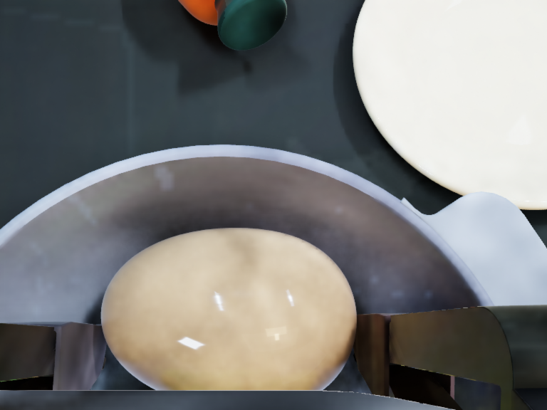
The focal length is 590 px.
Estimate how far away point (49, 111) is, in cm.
18.7
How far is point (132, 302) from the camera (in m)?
0.13
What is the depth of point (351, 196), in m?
0.13
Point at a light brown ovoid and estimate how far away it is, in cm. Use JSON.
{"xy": [165, 314], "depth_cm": 12.4}
